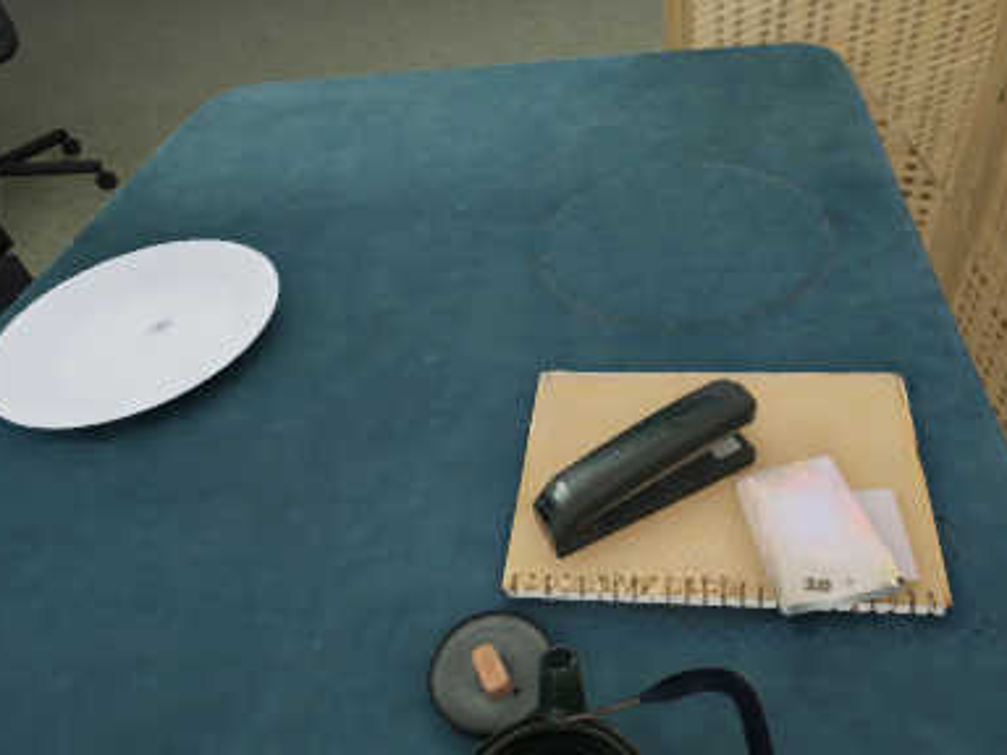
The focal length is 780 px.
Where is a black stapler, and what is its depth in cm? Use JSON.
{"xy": [565, 507], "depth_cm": 37.5}
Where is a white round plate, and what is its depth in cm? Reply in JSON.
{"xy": [145, 357], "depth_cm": 55.5}
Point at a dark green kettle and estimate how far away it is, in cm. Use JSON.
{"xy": [554, 727], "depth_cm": 27.0}
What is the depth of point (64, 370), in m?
0.554
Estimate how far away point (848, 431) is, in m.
0.428
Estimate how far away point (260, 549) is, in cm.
42.4
